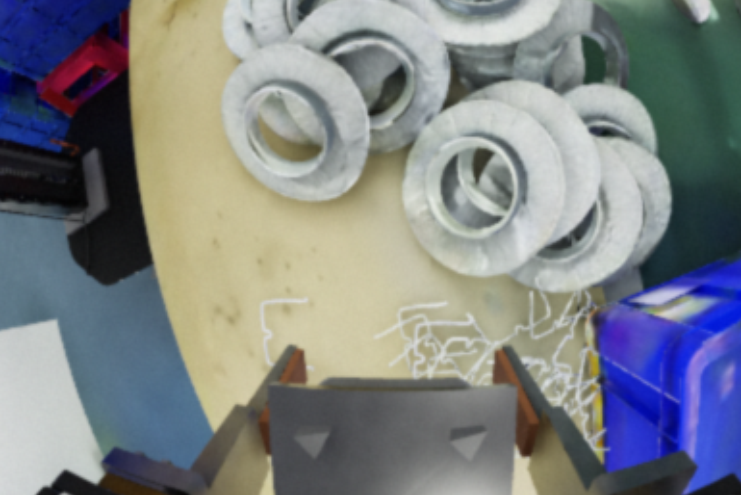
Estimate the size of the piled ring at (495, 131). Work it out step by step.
Real size ≈ 12.4 cm
Edge pixels: (444, 265), (521, 112)
Size in the image = √((521 - 444)² + (265 - 112)²) = 171 px
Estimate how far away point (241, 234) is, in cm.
30.0
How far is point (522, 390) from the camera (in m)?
0.108
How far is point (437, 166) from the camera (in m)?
0.267
